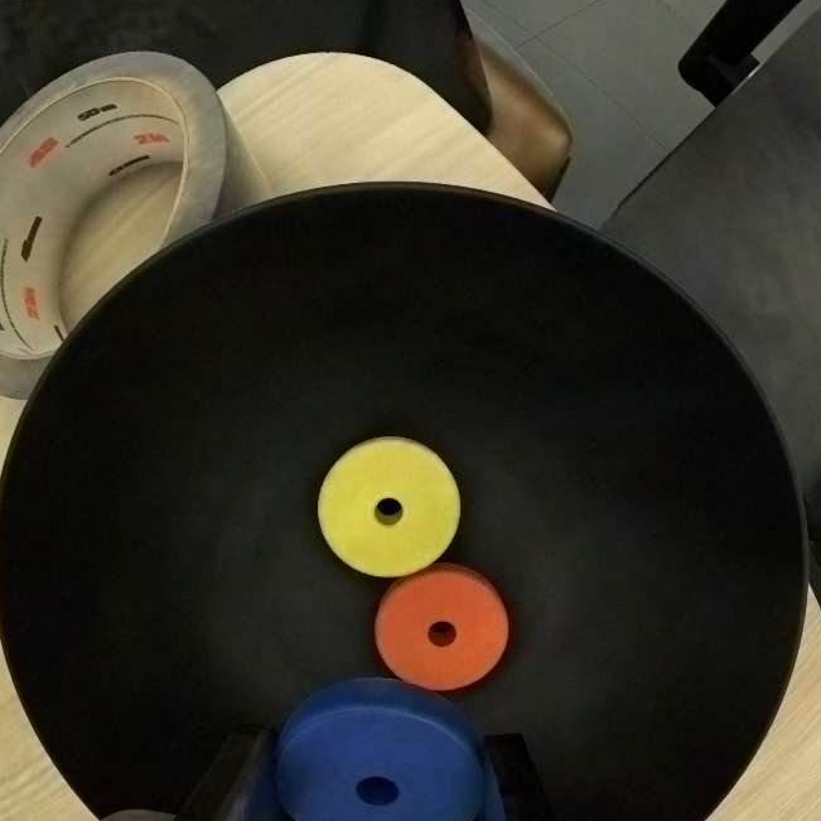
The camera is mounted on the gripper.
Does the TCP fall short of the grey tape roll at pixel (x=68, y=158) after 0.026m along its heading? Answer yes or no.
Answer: yes
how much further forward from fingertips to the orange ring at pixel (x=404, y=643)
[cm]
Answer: 5.1cm
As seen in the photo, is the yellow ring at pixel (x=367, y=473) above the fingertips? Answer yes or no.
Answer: yes
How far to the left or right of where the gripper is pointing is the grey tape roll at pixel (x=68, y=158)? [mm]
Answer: left 101mm
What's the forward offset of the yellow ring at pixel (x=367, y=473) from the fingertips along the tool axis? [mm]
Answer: 49mm
